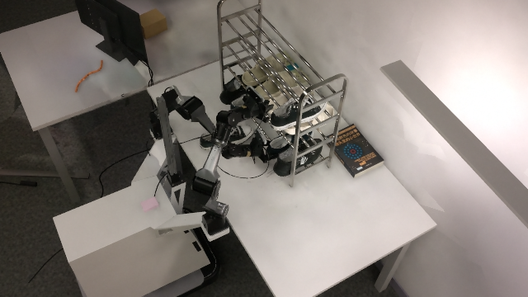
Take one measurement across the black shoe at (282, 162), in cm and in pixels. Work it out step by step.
True size ≈ 12.0 cm
Edges: (281, 176), (284, 150)
Size in the image = √((284 - 281)² + (176 - 150)²) = 26 px
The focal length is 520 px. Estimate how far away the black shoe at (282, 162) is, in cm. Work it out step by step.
Distance = focal length · true size / size in the image = 520 · 12.0 / 26 = 240.0 cm
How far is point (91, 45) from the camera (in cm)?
297.2
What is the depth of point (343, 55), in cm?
245.8
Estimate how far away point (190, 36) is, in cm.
304.8
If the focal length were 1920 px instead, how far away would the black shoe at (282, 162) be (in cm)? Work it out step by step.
Distance = focal length · true size / size in the image = 1920 · 12.0 / 26 = 886.2 cm
